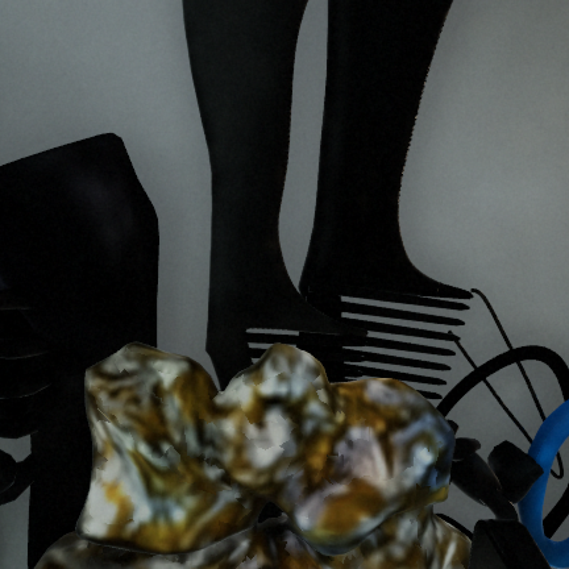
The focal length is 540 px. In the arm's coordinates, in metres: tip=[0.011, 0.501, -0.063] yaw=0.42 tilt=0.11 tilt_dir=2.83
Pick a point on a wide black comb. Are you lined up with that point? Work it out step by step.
Wide black comb: at (358, 112)
Going straight down, the gripper lands at: (230, 456)
Error right in the image ≈ 0.027 m
Error up in the image ≈ 0.071 m
Image right, in the arm's axes = (cos(yaw), sin(yaw)) = (cos(0.42), sin(0.42)) = (0.913, 0.408)
Image up, in the arm's axes = (-sin(yaw), cos(yaw)) = (-0.408, 0.913)
Move = error right × image right + error up × image up = 0.027 × (0.913, 0.408) + 0.071 × (-0.408, 0.913) = (-0.004, 0.076) m
New position = tip + move = (0.011, 0.501) + (-0.004, 0.076) = (0.007, 0.577) m
Length of the move = √((-0.004)² + 0.076²) = 0.076 m
Lined up (within 0.02 m)? 0.076 ≥ 0.02, so no
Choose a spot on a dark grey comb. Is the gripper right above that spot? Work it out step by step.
Dark grey comb: at (236, 58)
Going straight down, the gripper lands at: (230, 456)
Error right in the image ≈ -0.003 m
Error up in the image ≈ 0.084 m
Image right, in the arm's axes = (cos(yaw), sin(yaw)) = (cos(0.42), sin(0.42)) = (0.913, 0.408)
Image up, in the arm's axes = (-sin(yaw), cos(yaw)) = (-0.408, 0.913)
Move = error right × image right + error up × image up = -0.003 × (0.913, 0.408) + 0.084 × (-0.408, 0.913) = (-0.037, 0.075) m
New position = tip + move = (0.011, 0.501) + (-0.037, 0.075) = (-0.026, 0.576) m
Length of the move = √((-0.037)² + 0.075²) = 0.084 m
Lined up (within 0.02 m)? 0.084 ≥ 0.02, so no
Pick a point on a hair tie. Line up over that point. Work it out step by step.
Hair tie: at (540, 354)
Going straight down, the gripper lands at: (230, 456)
Error right in the image ≈ 0.077 m
Error up in the image ≈ 0.011 m
Image right, in the arm's axes = (cos(yaw), sin(yaw)) = (cos(0.42), sin(0.42)) = (0.913, 0.408)
Image up, in the arm's axes = (-sin(yaw), cos(yaw)) = (-0.408, 0.913)
Move = error right × image right + error up × image up = 0.077 × (0.913, 0.408) + 0.011 × (-0.408, 0.913) = (0.066, 0.041) m
New position = tip + move = (0.011, 0.501) + (0.066, 0.041) = (0.077, 0.542) m
Length of the move = √(0.066² + 0.041²) = 0.078 m
Lined up before moving (within 0.02 m)? 0.078 ≥ 0.02, so no
